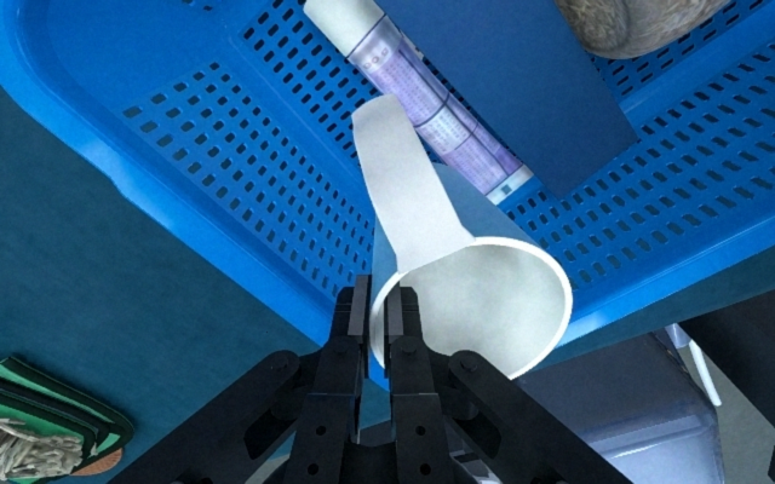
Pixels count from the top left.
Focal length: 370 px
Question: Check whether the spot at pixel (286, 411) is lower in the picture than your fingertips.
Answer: Yes.

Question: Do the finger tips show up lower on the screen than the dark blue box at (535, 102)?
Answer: Yes.

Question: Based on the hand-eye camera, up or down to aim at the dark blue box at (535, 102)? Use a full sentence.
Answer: As shown by the wrist cam, the gripper reaches the dark blue box at (535, 102) in aim by moving up.

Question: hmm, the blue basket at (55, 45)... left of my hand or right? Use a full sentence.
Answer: With the gripper as reference, the blue basket at (55, 45) sits to the left.

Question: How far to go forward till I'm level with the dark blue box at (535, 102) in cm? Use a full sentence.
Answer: In the gripper's forward direction, the gap from the tips to the dark blue box at (535, 102) measures 7.8 centimetres.

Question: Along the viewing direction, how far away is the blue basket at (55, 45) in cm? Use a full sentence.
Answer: The range from the camera to the blue basket at (55, 45) is 13.0 centimetres.

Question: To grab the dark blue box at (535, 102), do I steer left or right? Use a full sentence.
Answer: To grasp the dark blue box at (535, 102), the jaws have to slide right.

